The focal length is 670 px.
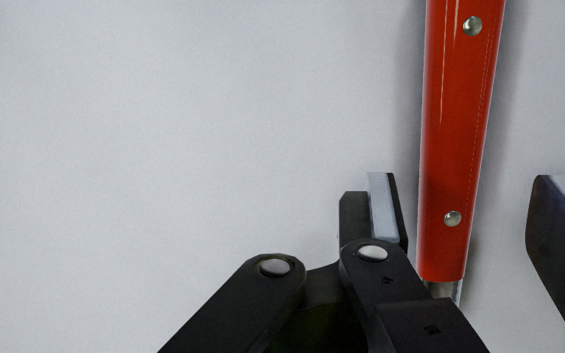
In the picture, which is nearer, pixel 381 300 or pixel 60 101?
pixel 381 300

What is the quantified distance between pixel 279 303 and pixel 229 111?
0.083m

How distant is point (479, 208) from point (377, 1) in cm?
6.5

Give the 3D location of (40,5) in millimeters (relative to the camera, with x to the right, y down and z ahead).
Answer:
(-63, -44, 173)

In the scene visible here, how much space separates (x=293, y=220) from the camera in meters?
0.192

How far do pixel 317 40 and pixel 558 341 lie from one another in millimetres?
118

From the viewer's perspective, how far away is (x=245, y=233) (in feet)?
0.639

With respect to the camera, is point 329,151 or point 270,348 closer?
point 270,348

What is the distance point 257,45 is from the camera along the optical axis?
0.174 m

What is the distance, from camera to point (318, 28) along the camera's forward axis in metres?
0.171

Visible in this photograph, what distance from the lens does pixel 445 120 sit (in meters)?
0.165

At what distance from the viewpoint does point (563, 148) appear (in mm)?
180

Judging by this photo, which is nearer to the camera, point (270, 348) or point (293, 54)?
point (270, 348)

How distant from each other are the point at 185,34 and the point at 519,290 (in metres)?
0.121

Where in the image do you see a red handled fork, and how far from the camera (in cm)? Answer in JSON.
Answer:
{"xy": [445, 113], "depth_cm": 16.4}

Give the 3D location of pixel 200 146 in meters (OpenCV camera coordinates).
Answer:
(-0.023, -0.008, 0.185)

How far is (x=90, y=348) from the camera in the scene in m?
0.213

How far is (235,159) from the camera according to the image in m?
0.186
